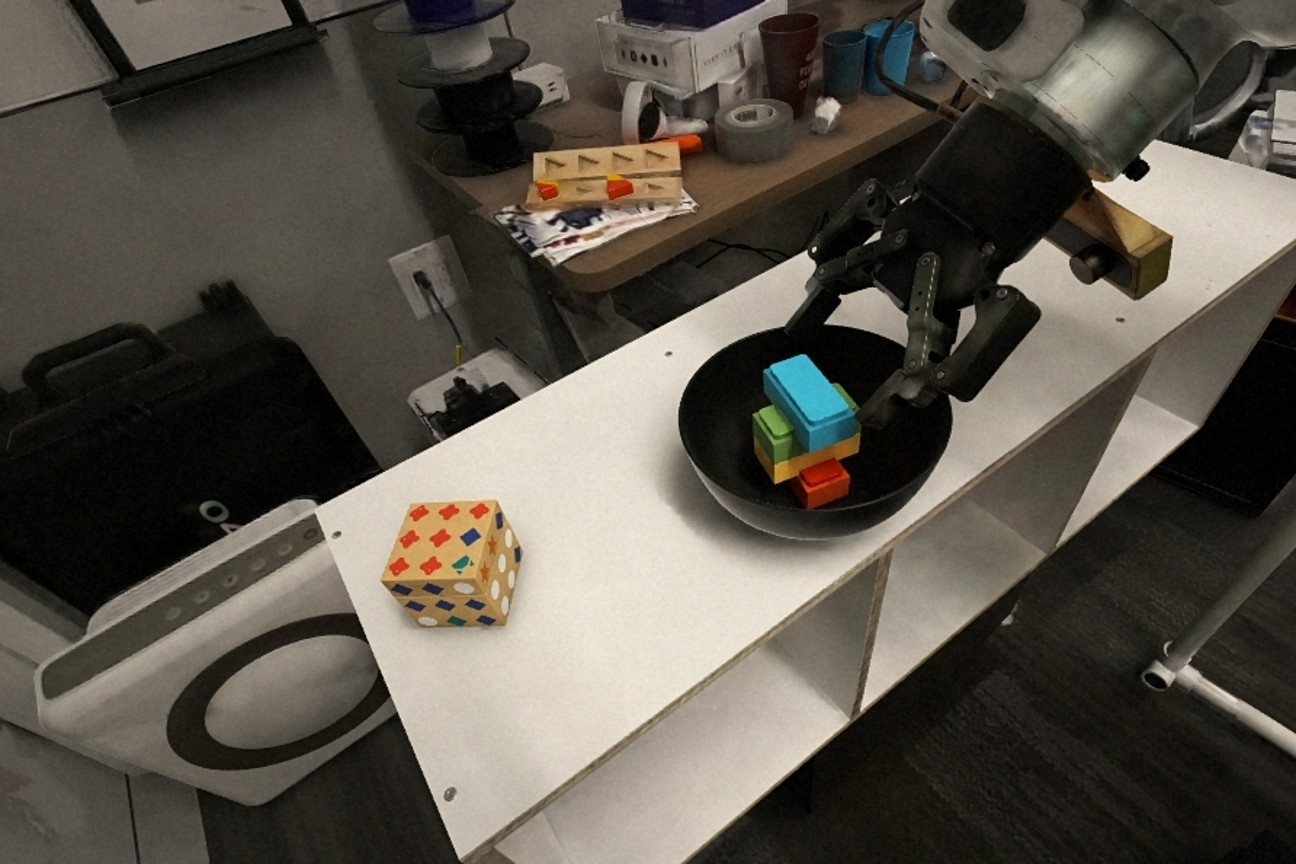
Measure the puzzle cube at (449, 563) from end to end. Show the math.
True span ≈ 8.3 cm
Edges: (388, 563), (520, 563)
Span in pixels = 520 − 388 = 132 px
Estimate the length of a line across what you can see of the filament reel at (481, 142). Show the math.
True span ≈ 19.6 cm
Edges: (431, 158), (543, 124)
Span in pixels = √((543 − 431)² + (158 − 124)²) = 117 px
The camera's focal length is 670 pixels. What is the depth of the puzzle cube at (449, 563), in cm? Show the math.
Distance = focal length × true span ÷ span in pixels = 670 × 8.3 ÷ 132 = 42.1 cm
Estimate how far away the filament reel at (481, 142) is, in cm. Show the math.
Distance = focal length × true span ÷ span in pixels = 670 × 19.6 ÷ 117 = 112.2 cm
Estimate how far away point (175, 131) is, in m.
1.019
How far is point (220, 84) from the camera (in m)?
1.020
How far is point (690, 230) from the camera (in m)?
0.882
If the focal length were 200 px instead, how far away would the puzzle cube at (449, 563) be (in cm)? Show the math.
Distance = focal length × true span ÷ span in pixels = 200 × 8.3 ÷ 132 = 12.6 cm
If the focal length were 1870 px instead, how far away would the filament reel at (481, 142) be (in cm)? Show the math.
Distance = focal length × true span ÷ span in pixels = 1870 × 19.6 ÷ 117 = 313.3 cm
